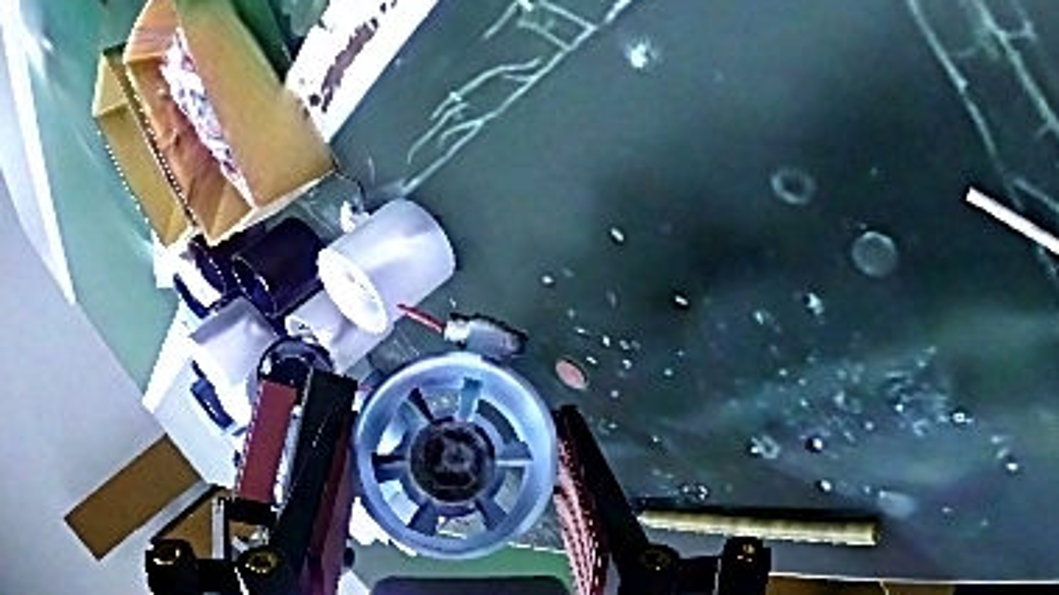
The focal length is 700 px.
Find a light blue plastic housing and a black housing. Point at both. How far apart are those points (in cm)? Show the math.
Light blue plastic housing: pixel (445, 462), depth ≈ 20.1 cm
Black housing: pixel (294, 269), depth ≈ 49.8 cm
Difference in the image plane ≈ 12.9 cm
Depth difference = 49.8 − 20.1 = 29.7 cm
Total distance = √(difference in the image plane² + depth difference²) = √(12.9² + 29.7²) = 32.4 cm
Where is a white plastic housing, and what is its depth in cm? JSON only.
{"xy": [386, 272], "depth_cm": 36.9}
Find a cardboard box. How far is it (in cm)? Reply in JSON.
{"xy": [289, 143], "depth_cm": 41.0}
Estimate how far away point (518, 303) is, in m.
0.381
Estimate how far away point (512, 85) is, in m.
0.287
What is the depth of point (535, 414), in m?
0.194
